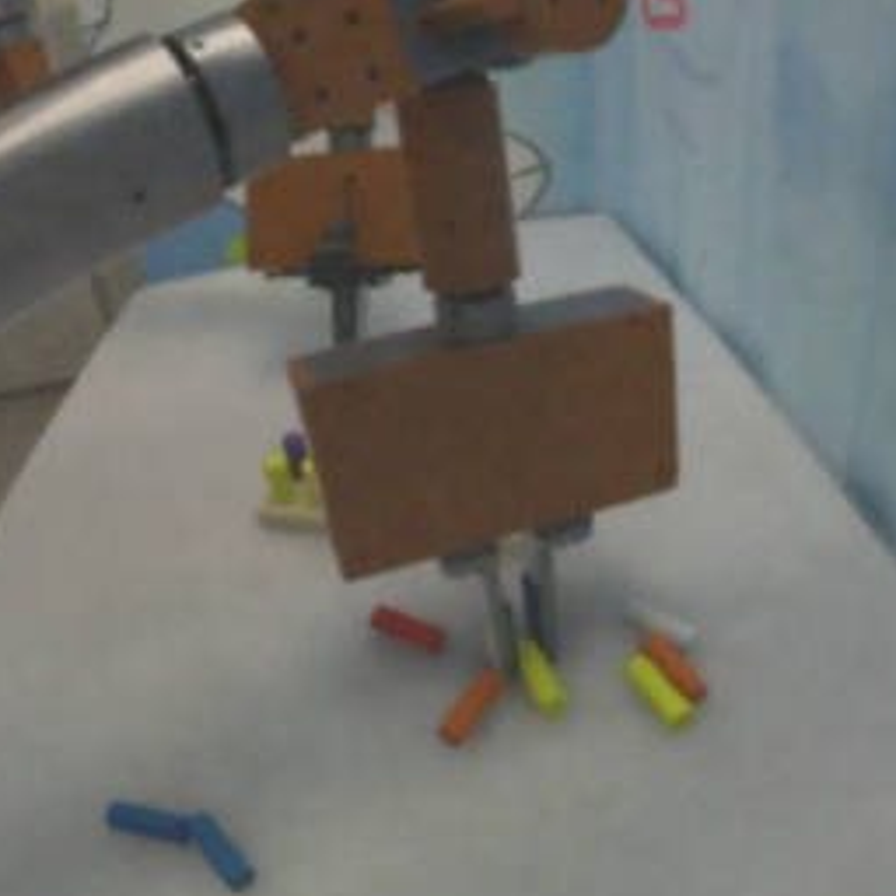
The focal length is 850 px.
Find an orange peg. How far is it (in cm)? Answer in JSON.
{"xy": [467, 722], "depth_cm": 38.6}
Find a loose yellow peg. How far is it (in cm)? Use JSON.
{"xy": [642, 673], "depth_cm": 39.8}
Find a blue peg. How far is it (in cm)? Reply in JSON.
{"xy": [138, 820], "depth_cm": 34.9}
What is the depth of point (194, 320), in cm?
82.0
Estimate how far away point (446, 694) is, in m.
0.416
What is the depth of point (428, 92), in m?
0.282
